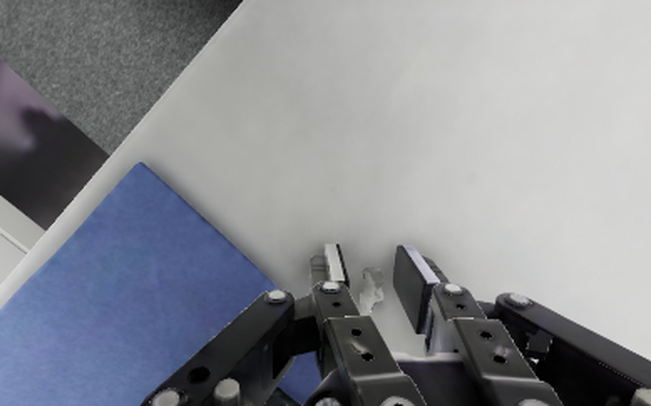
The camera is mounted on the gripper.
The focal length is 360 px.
[request] distance camera the point at column 258, row 223
Roughly is fine.
[reply] Around 0.16 m.
[request] Given 0.4 m, is the point at column 62, row 326 nearer the camera than that? True or false?
[reply] True.
[request] Where along the depth axis is the point at column 357, row 209, counting from the camera? Roughly is fine.
[reply] Around 0.16 m.
[request] Who's closer to the camera, the point at column 553, row 360 or the point at column 472, row 209?
[reply] The point at column 553, row 360.
